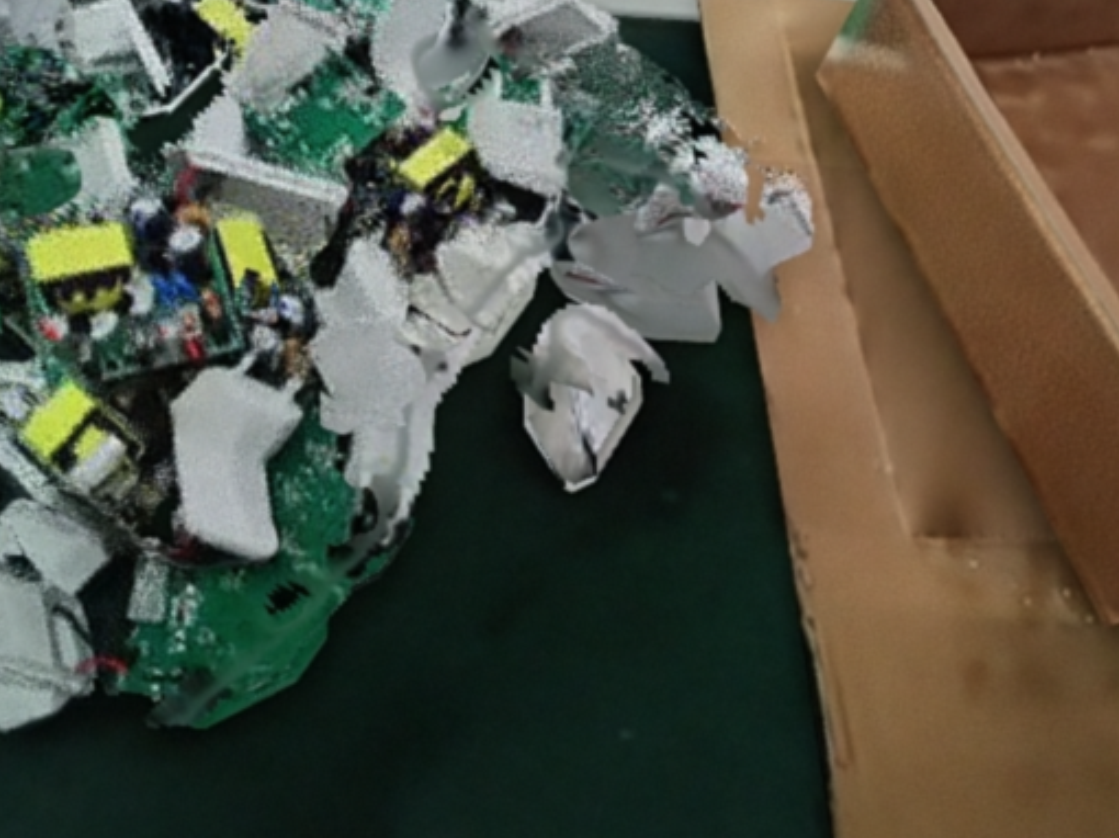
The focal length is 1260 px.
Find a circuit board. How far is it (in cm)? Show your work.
Position in the image: (126, 470)
Edges: (66, 510), (81, 371)
Size in pixels = √((81 − 66)² + (510 − 371)²) = 140 px
Real size ≈ 3.6 cm
Depth = focal length × real size ÷ size in pixels = 1260 × 3.6 ÷ 140 = 32.4 cm
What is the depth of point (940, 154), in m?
0.453
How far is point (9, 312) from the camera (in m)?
0.346
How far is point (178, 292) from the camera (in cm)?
34.3
